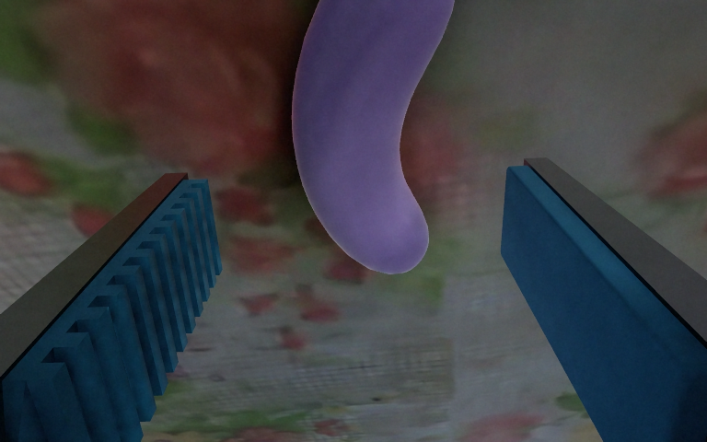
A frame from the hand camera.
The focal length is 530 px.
Input: Depth to pixel 204,375, please. (in m) Format: JSON
Output: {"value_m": 0.186}
Input: Let me know the depth of pixel 272,293. (in m) Format: JSON
Output: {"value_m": 0.150}
Input: Please tell me the depth of pixel 312,43 as seen from the camera. (in m) Format: JSON
Output: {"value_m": 0.076}
Input: Is pixel 57,17 nearer to the camera than pixel 10,188, or the other way round? Format: JSON
Output: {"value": "pixel 57,17"}
